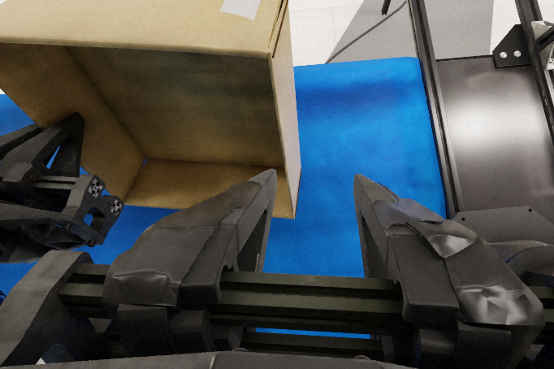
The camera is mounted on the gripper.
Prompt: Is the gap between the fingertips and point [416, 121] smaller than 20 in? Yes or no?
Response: Yes.

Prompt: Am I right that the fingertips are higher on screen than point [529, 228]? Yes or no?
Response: Yes.

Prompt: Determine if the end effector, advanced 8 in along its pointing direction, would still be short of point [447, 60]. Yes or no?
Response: Yes.

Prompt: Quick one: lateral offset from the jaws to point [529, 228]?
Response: Right 9.8 in.

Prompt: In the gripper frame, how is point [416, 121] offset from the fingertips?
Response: Right 5.2 in, down 4.2 in and forward 11.6 in.

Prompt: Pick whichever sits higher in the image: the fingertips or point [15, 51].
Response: Point [15, 51].

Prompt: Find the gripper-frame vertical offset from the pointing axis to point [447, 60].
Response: Down 1.5 in.

